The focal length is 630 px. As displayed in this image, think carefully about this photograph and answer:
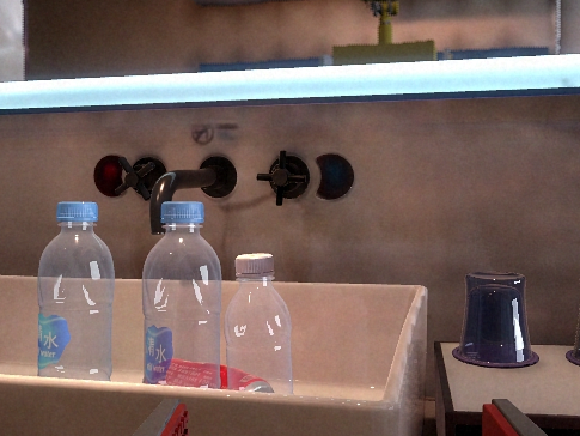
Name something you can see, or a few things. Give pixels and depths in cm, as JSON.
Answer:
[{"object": "clear cup", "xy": [492, 316], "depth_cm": 63.8}, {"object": "blue cap", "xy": [179, 210], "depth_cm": 48.8}, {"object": "coaster", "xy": [569, 357], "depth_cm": 65.1}, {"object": "clear water bottle", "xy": [190, 270], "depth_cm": 47.8}, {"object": "black tap spout", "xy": [219, 182], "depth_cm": 84.4}, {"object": "short clear bottle", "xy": [267, 358], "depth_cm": 50.1}]

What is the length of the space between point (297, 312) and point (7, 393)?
0.377 m

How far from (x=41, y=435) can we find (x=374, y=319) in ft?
1.306

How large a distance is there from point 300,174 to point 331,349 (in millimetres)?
235

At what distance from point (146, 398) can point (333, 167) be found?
492 mm

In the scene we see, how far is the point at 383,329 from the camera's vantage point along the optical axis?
0.717 metres

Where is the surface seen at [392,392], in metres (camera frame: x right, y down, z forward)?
(0.061, 0.103, 0.377)

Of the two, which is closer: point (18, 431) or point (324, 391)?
point (18, 431)

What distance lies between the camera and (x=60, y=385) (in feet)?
1.352

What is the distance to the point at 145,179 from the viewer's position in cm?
87.2

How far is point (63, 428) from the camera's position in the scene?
1.357ft

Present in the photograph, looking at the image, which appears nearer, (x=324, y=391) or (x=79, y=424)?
(x=79, y=424)

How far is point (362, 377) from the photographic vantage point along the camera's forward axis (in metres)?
0.717

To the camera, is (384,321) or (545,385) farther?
(384,321)

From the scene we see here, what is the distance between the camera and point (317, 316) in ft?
2.426

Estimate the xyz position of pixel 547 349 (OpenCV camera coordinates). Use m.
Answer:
(0.284, 0.145, 0.695)

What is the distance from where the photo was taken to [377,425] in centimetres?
35.7

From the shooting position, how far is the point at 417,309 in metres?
0.600
